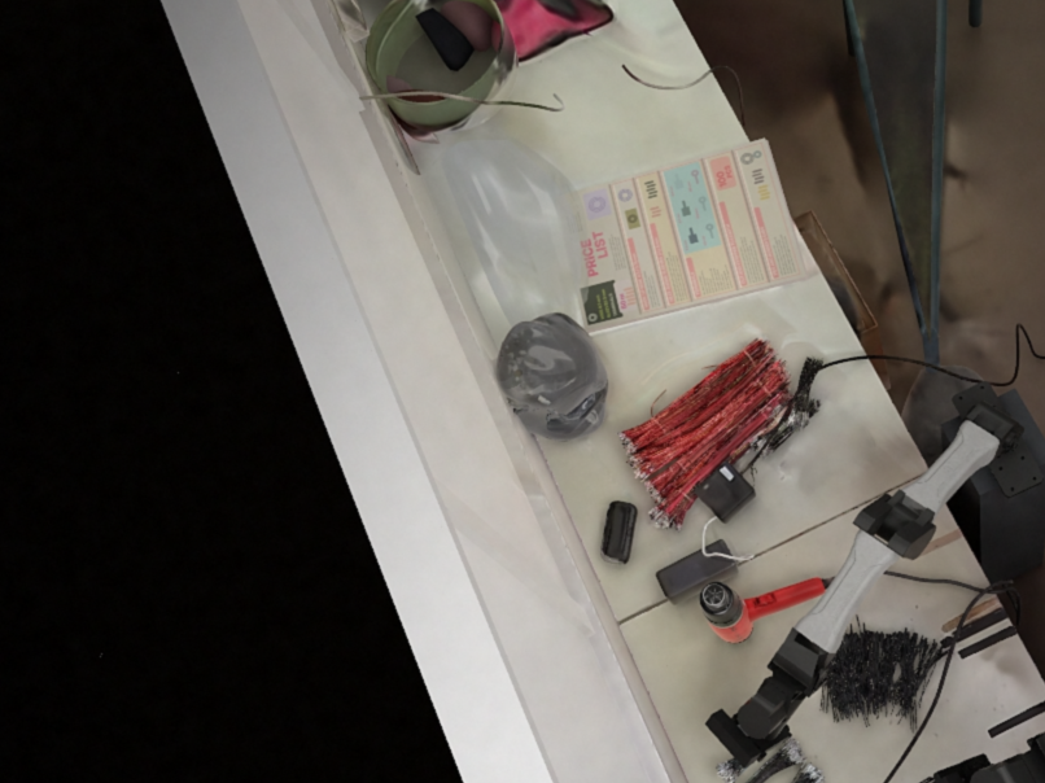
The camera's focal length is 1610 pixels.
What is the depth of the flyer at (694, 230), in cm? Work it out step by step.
Real size ≈ 37.6 cm
Opposite edges: (588, 257), (788, 208)
Size in the image = √((788 − 588)² + (257 − 208)²) = 206 px
Distance = focal length × real size / size in the image = 1610 × 37.6 / 206 = 293.9 cm
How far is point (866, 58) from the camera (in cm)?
334.1
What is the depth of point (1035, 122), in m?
3.679
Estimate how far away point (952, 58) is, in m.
3.776
